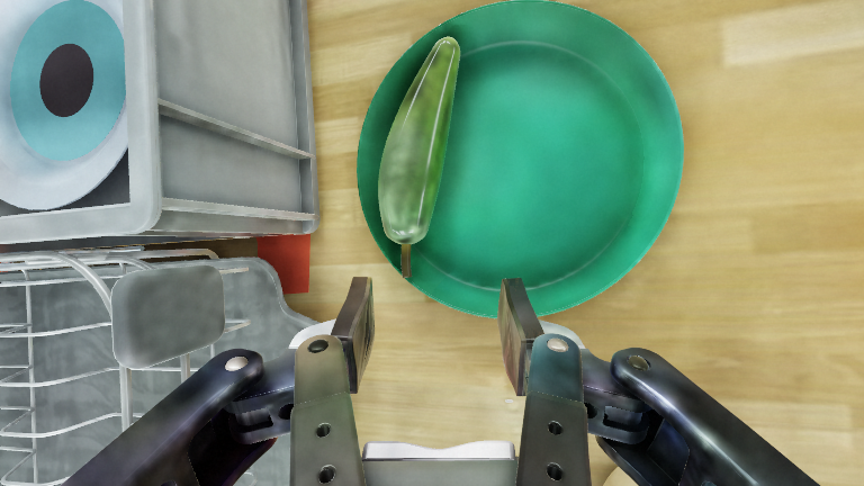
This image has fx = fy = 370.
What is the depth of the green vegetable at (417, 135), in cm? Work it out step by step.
Actual span ≈ 12.2 cm
Edge pixels: (396, 242), (436, 41)
Span in the image = √((436 − 396)² + (242 − 41)²) = 205 px
Distance from the camera = focal length × actual span / span in the image = 370 × 12.2 / 205 = 22.0 cm
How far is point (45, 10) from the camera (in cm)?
32.7
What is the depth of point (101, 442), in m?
0.28
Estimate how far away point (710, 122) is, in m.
0.21
